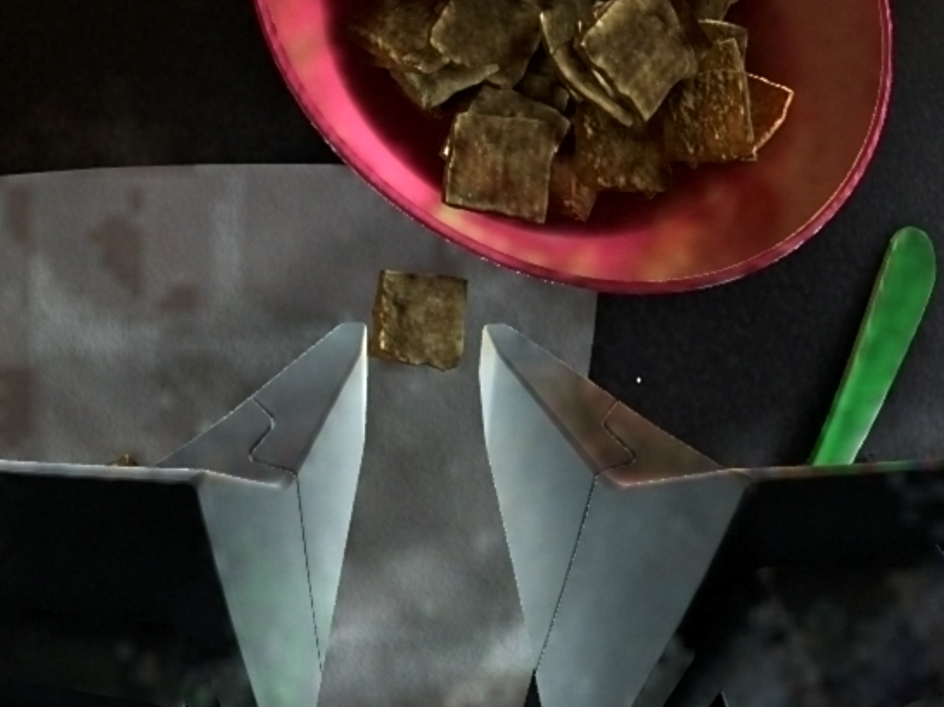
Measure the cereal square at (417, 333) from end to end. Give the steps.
True size ≈ 2.0 cm
Edges: (415, 366), (421, 273)
Size in the image = √((421 − 415)² + (366 − 273)²) = 93 px
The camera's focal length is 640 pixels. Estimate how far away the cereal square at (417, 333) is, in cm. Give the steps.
Distance = focal length × true size ÷ size in the image = 640 × 2.0 ÷ 93 = 13.8 cm
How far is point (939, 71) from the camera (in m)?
0.122
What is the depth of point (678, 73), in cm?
10.5
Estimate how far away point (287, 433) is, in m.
0.069
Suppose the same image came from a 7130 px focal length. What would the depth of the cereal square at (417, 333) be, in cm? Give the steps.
Distance = focal length × true size ÷ size in the image = 7130 × 2.0 ÷ 93 = 153.3 cm
